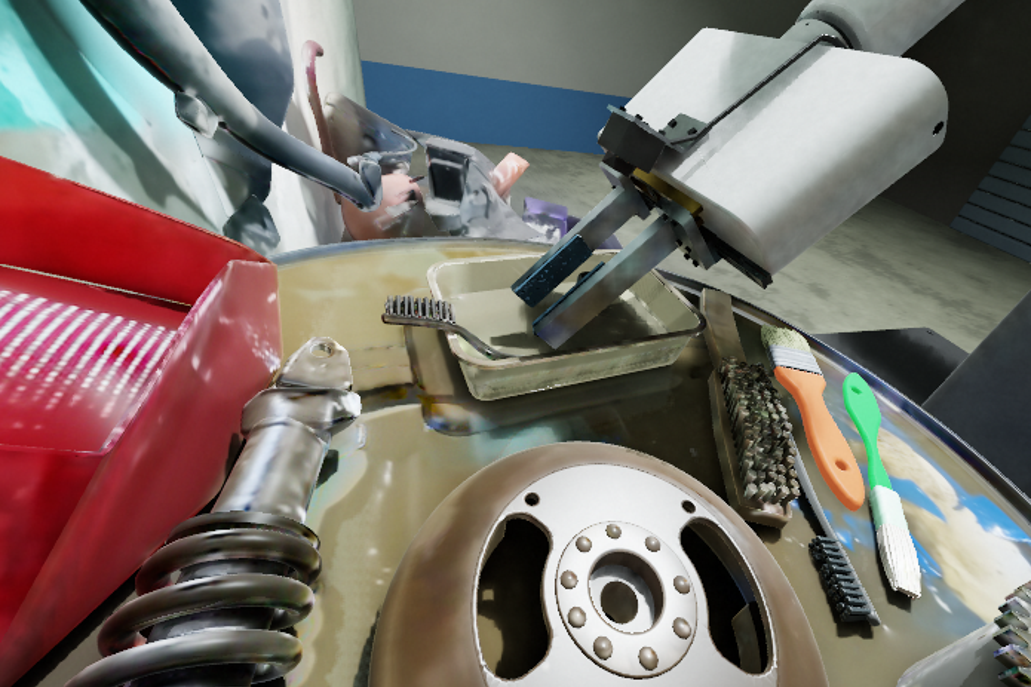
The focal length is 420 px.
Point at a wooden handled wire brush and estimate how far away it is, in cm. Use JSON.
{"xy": [760, 485], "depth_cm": 20.4}
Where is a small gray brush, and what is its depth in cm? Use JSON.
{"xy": [847, 594], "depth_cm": 18.3}
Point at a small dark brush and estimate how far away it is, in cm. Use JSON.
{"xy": [426, 315], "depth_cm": 22.8}
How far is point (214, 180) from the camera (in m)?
0.486
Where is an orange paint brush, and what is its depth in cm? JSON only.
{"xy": [788, 361], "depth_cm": 31.7}
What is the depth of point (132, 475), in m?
0.137
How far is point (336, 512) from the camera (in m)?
0.187
